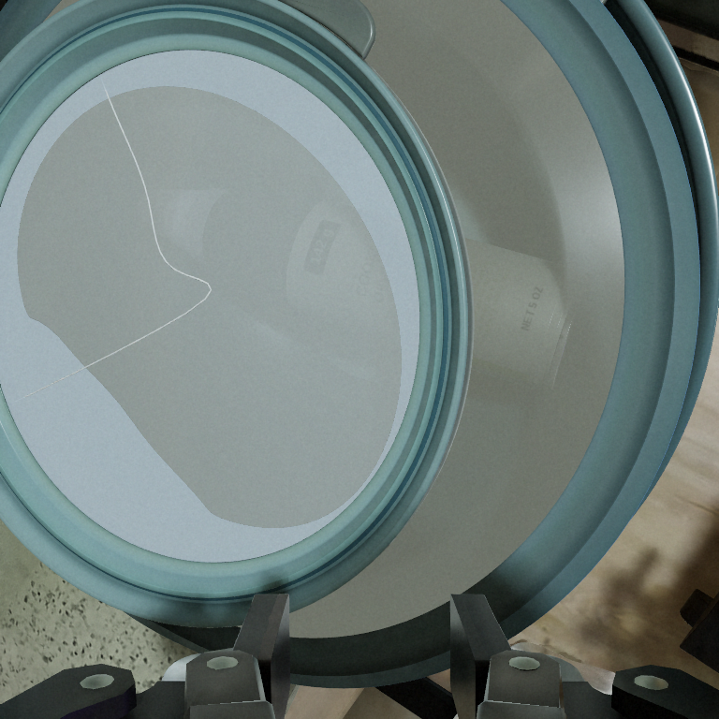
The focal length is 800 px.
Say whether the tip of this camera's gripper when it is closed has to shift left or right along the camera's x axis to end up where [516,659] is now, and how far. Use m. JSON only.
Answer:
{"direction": "right", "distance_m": 0.023}

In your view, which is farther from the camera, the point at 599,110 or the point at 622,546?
the point at 622,546

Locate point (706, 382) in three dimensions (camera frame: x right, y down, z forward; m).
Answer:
(0.506, 0.033, 1.160)

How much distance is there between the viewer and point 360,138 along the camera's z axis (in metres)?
0.256

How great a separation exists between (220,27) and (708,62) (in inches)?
8.13

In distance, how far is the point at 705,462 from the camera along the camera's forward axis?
117.2 centimetres

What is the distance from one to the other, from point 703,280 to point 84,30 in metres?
0.227

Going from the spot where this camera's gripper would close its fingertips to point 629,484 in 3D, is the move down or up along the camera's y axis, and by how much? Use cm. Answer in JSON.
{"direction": "up", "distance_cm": 2.2}

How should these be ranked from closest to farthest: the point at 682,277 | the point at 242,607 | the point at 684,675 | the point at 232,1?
the point at 684,675 → the point at 682,277 → the point at 232,1 → the point at 242,607

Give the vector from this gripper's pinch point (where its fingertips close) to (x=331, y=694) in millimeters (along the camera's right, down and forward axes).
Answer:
(-34, 323, 736)

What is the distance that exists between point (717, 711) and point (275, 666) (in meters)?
0.074

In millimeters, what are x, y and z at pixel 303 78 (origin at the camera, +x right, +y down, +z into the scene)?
(-18, -92, 260)

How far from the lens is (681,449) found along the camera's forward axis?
118.2cm

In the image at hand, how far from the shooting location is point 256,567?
0.945 ft

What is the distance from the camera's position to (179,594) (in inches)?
11.55

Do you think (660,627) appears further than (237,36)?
Yes

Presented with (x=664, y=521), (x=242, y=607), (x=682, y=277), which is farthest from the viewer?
(x=664, y=521)

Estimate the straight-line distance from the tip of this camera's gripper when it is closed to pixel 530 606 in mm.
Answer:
100

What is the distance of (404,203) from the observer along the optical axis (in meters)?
0.252

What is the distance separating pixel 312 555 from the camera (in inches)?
10.85

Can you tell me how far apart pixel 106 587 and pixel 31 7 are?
22.3 centimetres

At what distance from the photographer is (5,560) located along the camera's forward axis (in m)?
0.529

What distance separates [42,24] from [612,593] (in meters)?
1.188

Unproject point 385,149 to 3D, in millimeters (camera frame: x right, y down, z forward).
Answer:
(8, -65, 247)

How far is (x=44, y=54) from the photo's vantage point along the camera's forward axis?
288 millimetres

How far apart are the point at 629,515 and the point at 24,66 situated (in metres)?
0.261

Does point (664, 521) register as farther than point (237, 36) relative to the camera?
Yes
